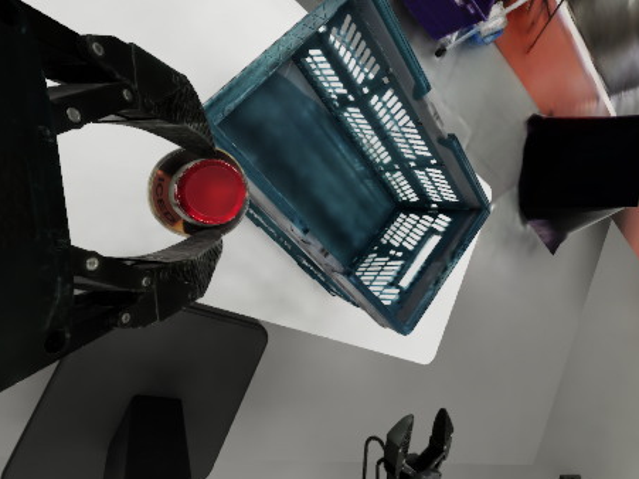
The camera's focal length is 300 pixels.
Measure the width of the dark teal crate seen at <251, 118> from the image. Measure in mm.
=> I'd say 377 mm.
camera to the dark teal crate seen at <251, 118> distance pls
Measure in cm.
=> 56 cm, roughly.
